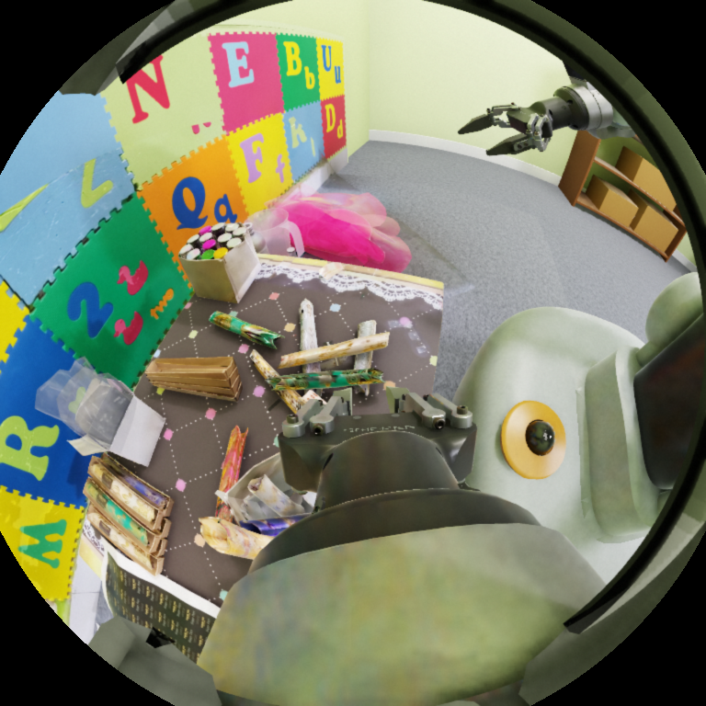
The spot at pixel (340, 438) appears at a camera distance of 11.4 centimetres.
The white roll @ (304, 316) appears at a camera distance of 34.4 centimetres.
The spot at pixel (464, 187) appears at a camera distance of 112.1 centimetres.
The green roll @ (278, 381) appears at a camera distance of 29.4 centimetres.
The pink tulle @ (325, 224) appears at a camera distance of 70.2 centimetres.
